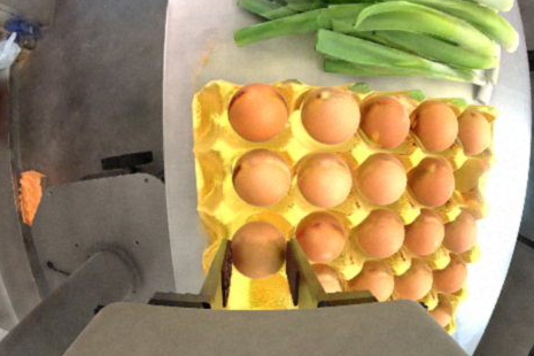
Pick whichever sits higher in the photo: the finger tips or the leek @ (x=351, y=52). the leek @ (x=351, y=52)
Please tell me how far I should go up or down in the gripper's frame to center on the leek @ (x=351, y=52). up 15.9 cm
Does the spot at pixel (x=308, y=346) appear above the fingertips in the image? no
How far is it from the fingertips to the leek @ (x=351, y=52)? roughly 18.1 cm
